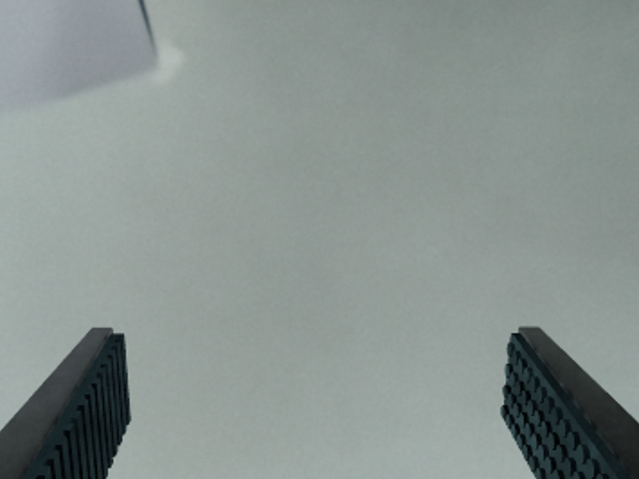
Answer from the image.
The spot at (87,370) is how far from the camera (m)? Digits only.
0.139

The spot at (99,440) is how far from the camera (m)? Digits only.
0.138

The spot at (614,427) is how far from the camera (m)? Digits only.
0.121

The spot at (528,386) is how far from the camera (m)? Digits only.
0.150

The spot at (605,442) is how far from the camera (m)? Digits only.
0.118

